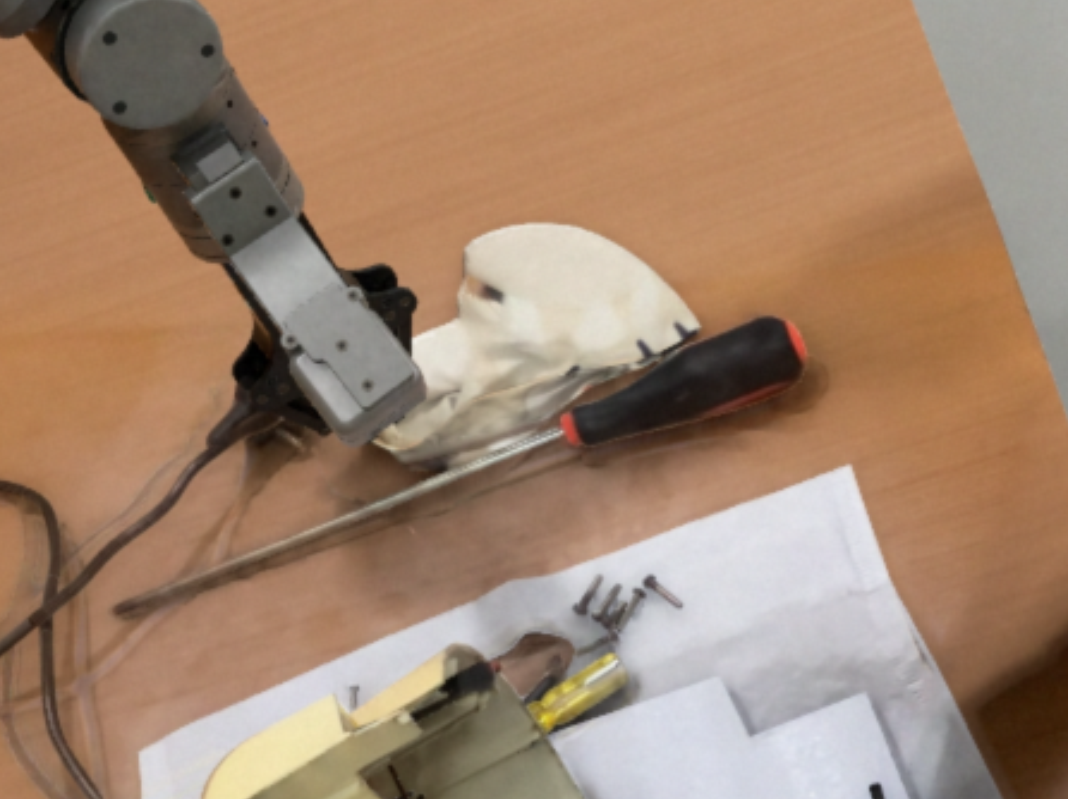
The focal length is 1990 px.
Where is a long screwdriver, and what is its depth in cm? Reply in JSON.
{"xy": [724, 374], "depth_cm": 90.1}
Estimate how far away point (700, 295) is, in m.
0.98
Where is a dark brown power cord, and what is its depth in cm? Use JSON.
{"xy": [231, 427], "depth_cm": 96.8}
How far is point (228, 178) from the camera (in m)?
0.79
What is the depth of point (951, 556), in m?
0.84
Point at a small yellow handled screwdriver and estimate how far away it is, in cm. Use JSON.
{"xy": [578, 692], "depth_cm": 83.0}
